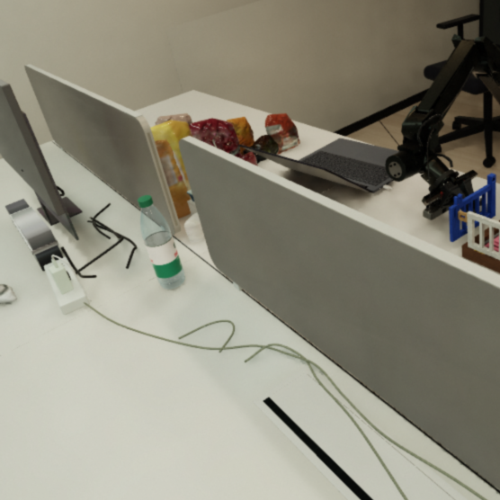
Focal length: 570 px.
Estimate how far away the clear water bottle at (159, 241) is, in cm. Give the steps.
Physical span ≈ 6.1 cm
Edge pixels: (145, 246), (172, 237)
Span in pixels = sqrt((172 - 145)^2 + (246 - 237)^2) = 28 px
Depth = focal length * physical span / span in pixels = 570 * 6.1 / 28 = 124.2 cm
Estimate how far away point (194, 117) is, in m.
2.40
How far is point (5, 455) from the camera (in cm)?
96.7
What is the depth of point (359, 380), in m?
0.97
